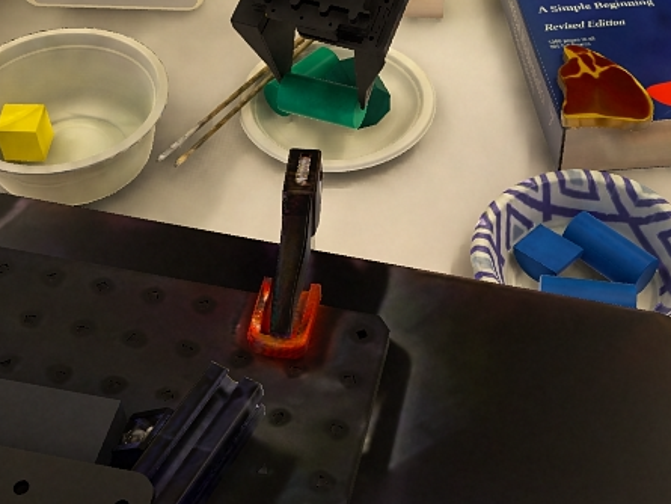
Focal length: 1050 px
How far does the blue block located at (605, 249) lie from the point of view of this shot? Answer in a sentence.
I'd estimate 26.8 inches.
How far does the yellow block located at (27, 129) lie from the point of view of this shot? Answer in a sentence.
I'd estimate 29.6 inches.
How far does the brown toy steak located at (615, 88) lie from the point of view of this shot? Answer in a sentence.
I'd estimate 29.3 inches.
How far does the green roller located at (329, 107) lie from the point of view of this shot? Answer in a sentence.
I'd estimate 29.1 inches.
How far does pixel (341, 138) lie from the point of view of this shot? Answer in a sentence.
I'd estimate 31.1 inches.
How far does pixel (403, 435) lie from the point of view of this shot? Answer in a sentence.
I'd estimate 18.3 inches.
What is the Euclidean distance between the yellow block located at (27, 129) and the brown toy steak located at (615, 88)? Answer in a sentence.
They're about 16.7 inches apart.
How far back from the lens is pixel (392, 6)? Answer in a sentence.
It's 26.8 inches away.
